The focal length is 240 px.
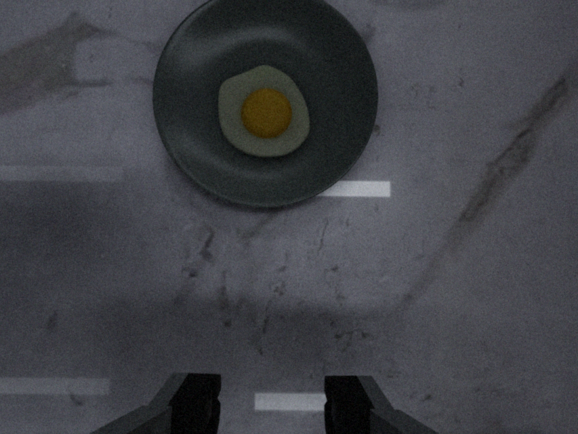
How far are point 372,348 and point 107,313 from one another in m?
0.23

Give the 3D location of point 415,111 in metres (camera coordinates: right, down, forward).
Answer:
(0.111, -0.094, 0.218)

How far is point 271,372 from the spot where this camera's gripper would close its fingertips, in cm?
14.8

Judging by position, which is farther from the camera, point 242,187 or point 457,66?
point 457,66

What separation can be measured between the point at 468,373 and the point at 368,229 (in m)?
0.15

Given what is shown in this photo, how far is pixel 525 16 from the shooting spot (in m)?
0.23

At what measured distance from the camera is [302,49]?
0.21m

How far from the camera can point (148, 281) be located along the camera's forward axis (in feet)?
0.67

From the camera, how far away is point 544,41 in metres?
0.23

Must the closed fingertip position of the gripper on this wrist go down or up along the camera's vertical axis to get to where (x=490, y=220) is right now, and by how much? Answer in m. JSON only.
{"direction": "up", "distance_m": 0.055}

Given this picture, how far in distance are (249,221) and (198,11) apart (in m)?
0.17

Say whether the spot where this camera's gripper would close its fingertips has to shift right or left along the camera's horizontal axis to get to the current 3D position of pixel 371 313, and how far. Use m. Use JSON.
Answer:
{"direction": "right", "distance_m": 0.076}

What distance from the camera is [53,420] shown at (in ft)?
0.64

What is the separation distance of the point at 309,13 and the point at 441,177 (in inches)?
7.04

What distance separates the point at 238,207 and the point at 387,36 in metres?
0.20

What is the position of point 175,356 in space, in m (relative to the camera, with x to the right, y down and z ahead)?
(-0.100, 0.120, 0.202)

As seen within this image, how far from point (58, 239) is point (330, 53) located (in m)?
0.29

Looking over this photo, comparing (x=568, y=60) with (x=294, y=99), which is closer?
(x=294, y=99)

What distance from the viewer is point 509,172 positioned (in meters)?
0.22

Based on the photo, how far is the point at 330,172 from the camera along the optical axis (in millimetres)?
195

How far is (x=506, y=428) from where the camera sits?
0.696ft

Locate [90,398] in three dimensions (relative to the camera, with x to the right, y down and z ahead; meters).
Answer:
(-0.172, 0.156, 0.197)

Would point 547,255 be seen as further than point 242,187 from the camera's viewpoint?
Yes

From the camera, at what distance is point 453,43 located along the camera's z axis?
221 mm

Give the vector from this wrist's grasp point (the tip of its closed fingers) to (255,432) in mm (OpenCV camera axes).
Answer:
(-24, 126, 125)
